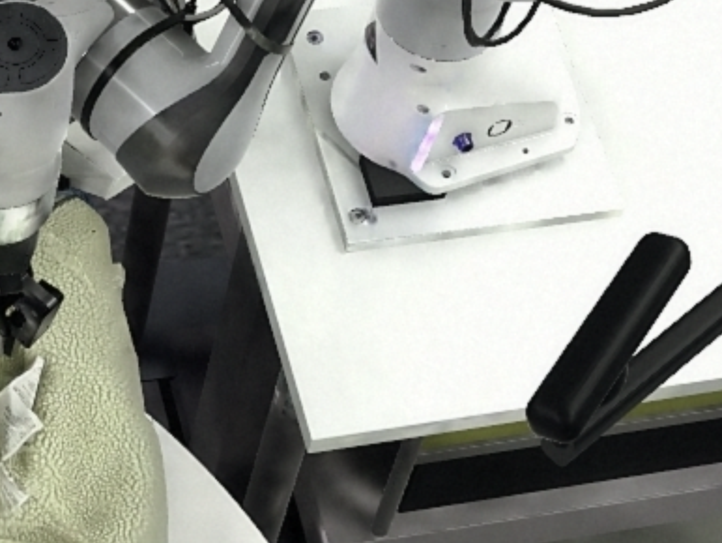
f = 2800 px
Q: Let me know whether point (x=438, y=4) is farther from the camera than 1.3 meters.
(A) No
(B) Yes
A: B
Q: Taking depth into account, what's the distance between point (x=51, y=362) and point (x=154, y=152)?
(A) 0.41 meters
(B) 1.34 meters
(C) 0.74 meters
(D) 0.23 meters
A: A
Q: Point (x=201, y=433) or point (x=51, y=362): which one is nearer the camera?
(A) point (x=51, y=362)
(B) point (x=201, y=433)
A: A
